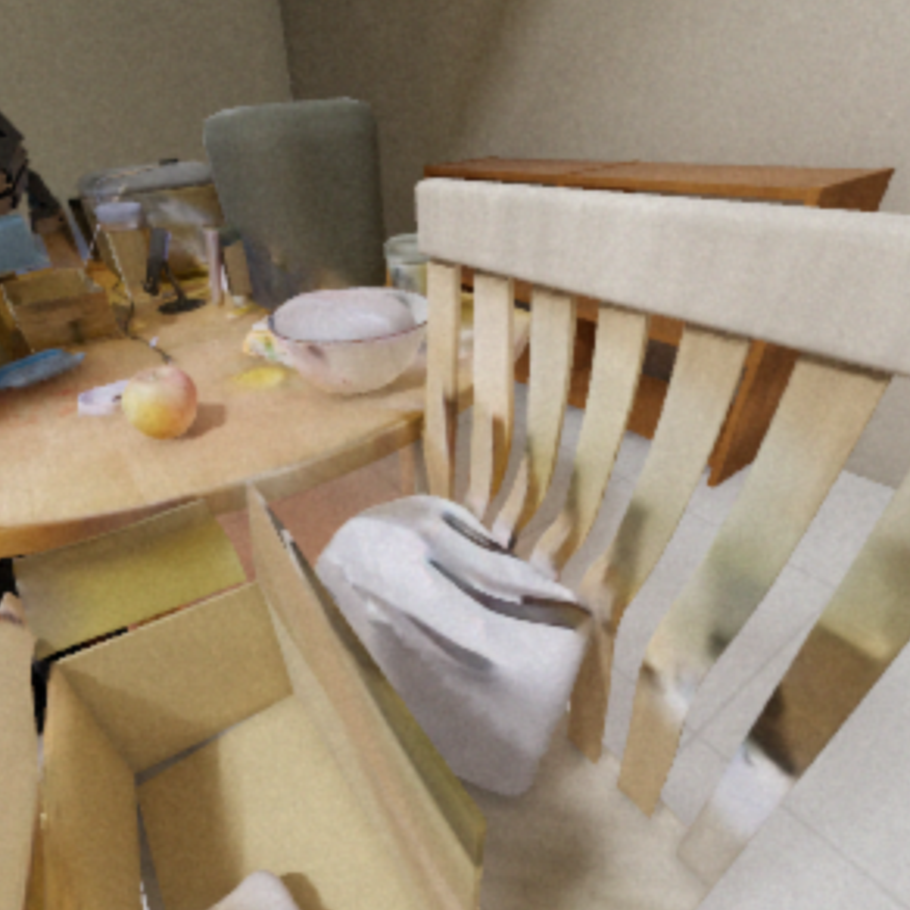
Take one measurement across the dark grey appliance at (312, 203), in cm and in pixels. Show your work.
Actual span ≈ 26.2 cm
Endpoints: (221, 210), (382, 198)
Span in the image = √((382 − 221)² + (210 − 198)²) = 161 px
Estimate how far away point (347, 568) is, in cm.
46.3
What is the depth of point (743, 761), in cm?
37.3
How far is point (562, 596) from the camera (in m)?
0.45
